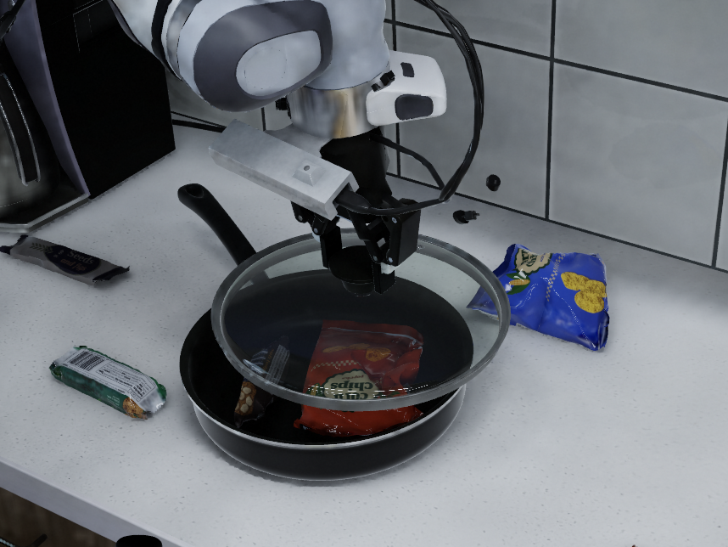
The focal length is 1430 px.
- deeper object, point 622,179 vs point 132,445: Point 622,179.
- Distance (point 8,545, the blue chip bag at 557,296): 0.60 m.
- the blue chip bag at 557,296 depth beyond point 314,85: 0.31 m.
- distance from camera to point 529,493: 1.26 m.
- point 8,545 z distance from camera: 1.41 m.
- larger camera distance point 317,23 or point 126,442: Point 126,442.
